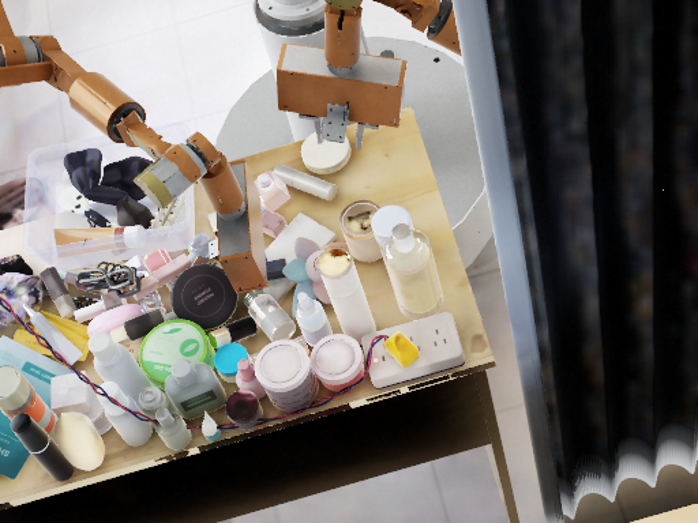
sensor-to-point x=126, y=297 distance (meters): 1.91
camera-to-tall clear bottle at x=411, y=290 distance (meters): 1.80
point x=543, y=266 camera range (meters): 1.73
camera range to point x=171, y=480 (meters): 1.95
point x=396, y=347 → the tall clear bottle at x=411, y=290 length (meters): 0.08
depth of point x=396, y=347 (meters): 1.78
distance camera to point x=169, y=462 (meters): 1.90
